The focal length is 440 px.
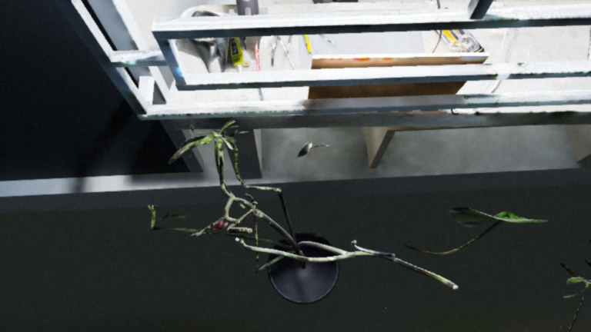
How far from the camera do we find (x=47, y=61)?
1.035m

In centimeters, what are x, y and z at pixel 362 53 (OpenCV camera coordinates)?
(19.5, -33.1, 129.6)

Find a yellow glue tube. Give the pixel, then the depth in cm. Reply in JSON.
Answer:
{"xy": [235, 45], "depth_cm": 128.1}

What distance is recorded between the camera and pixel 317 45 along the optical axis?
4.281 feet

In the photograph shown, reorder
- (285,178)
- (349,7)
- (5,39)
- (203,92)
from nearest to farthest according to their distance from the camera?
(5,39) < (203,92) < (349,7) < (285,178)

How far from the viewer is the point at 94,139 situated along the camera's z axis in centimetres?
143.7

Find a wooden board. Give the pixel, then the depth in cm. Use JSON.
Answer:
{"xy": [318, 60], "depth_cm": 93.5}

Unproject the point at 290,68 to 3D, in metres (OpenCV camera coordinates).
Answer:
(-0.014, -0.284, 1.277)

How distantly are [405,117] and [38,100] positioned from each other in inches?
39.80

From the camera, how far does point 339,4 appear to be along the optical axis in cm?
136.2

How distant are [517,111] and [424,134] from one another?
60.2 centimetres

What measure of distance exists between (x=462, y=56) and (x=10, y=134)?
4.322ft

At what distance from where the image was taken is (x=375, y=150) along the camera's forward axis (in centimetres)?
164.6

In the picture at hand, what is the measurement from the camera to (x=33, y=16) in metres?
0.895

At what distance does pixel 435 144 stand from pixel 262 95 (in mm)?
891

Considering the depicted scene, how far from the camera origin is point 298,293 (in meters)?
1.560

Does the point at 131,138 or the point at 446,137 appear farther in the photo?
the point at 446,137

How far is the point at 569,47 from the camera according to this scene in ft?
4.309

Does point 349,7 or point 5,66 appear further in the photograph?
point 349,7
